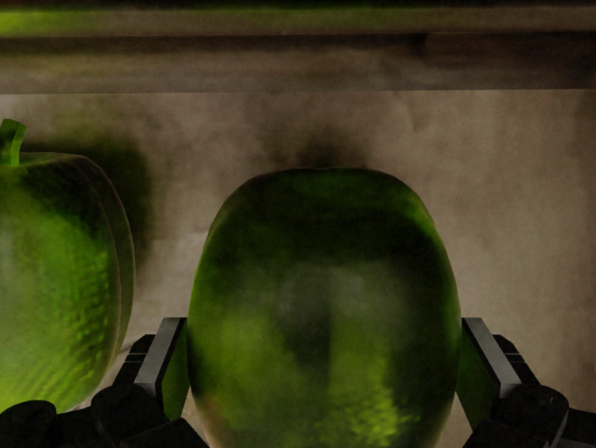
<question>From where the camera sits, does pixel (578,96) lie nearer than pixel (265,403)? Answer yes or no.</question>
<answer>No</answer>
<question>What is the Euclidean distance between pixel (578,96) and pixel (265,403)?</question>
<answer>Approximately 188 mm</answer>
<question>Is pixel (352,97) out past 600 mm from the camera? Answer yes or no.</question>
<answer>No</answer>
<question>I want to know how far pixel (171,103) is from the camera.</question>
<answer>Approximately 245 mm</answer>
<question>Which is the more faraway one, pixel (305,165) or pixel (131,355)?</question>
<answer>Pixel (305,165)</answer>
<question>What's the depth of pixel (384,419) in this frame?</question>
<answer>Approximately 144 mm</answer>
